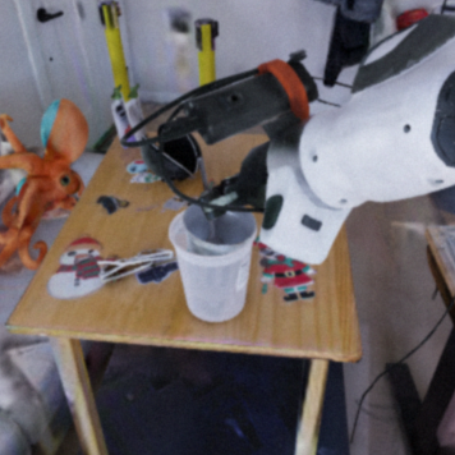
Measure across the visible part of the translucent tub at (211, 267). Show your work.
Physical size ≈ 9.8 cm
Edges: (177, 262), (248, 274)
Size in the image = √((248 − 177)² + (274 − 262)²) = 72 px
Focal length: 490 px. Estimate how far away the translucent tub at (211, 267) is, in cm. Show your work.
Distance = focal length × physical size ÷ size in the image = 490 × 9.8 ÷ 72 = 66.7 cm
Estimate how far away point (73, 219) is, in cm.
91.2
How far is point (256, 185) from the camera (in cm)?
47.8
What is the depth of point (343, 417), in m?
1.15
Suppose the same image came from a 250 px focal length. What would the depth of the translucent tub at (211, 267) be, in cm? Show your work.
Distance = focal length × physical size ÷ size in the image = 250 × 9.8 ÷ 72 = 34.0 cm
